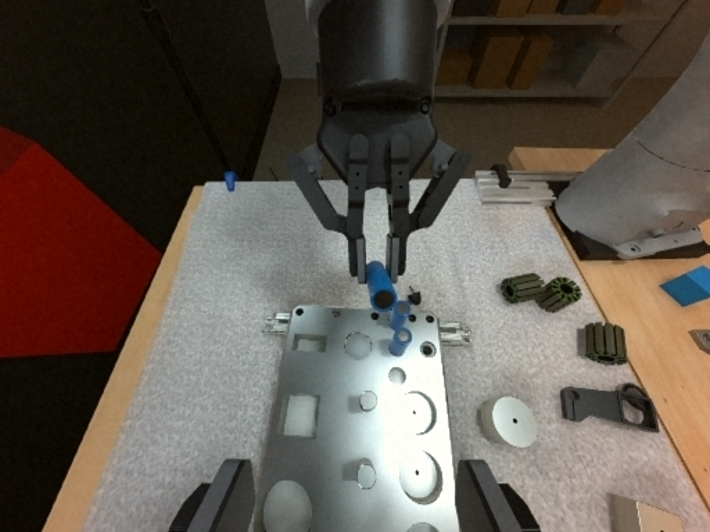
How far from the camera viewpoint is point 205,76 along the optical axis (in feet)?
3.723

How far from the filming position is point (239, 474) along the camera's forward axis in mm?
72

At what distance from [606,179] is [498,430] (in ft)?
1.304

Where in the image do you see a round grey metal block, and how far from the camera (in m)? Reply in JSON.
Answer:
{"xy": [512, 412], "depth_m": 0.291}

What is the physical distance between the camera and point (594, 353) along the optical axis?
1.094 feet

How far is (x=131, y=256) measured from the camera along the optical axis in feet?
2.449

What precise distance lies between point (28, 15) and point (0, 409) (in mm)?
760

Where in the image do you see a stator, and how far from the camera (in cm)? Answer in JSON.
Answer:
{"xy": [596, 338], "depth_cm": 33.4}

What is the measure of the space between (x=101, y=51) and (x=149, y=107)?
160mm

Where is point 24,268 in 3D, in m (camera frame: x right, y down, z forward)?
(-0.645, 0.004, 0.505)

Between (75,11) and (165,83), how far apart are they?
0.953ft

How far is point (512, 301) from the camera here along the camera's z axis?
1.255 feet

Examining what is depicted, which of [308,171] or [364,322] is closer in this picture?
[308,171]

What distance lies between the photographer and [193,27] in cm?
104.8

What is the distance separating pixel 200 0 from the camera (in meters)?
1.097

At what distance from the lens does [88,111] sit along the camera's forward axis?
2.066 feet

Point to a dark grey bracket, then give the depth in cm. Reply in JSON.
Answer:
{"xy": [606, 401], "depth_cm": 30.9}

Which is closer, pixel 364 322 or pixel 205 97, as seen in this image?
pixel 364 322

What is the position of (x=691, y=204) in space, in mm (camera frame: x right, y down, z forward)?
(471, -86, 362)
